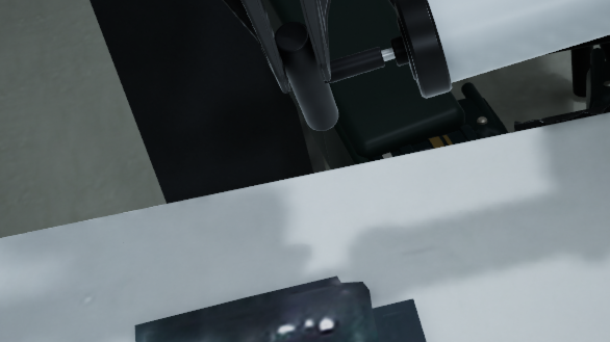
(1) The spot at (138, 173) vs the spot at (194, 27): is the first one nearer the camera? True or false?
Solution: False
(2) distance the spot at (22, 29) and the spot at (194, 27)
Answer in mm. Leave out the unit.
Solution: 1010
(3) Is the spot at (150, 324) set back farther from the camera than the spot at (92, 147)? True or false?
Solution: False
